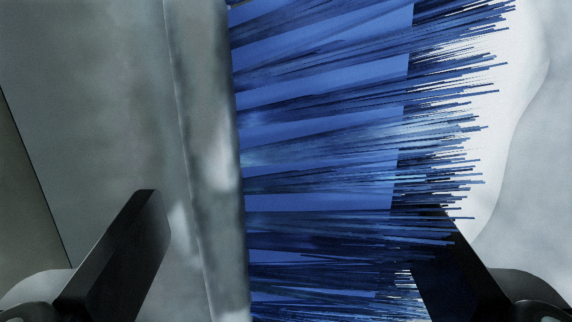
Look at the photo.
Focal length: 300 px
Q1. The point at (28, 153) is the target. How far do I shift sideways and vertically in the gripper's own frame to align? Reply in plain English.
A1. In the end effector's frame, pointing the fingers straight at the point at (28, 153) calls for a shift of 8.5 cm to the left and 1.4 cm up.

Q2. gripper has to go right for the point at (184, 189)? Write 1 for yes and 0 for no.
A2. 0

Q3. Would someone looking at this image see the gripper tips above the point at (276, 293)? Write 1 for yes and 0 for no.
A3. 1.

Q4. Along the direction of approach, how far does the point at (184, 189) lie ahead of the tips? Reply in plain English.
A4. Ignoring sideways offset, the point at (184, 189) is ahead of the fingertips along the gripper's pointing direction by 1.4 cm.

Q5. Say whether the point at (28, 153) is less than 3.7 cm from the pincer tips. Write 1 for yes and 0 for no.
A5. 0

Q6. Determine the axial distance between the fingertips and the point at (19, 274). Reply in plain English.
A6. Ignoring sideways offset, the point at (19, 274) is ahead of the fingertips along the gripper's pointing direction by 1.8 cm.

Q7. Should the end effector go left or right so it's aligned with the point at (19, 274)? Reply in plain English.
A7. The point at (19, 274) lies to the gripper's left.

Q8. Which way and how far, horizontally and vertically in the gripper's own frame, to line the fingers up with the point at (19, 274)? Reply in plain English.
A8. The sideways and vertical offset from the gripper's axis to the point at (19, 274) is 13.2 cm to the left and 6.3 cm down.

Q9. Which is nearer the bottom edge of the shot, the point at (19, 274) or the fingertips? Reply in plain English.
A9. The point at (19, 274) is closer to the bottom edge than the fingertips.

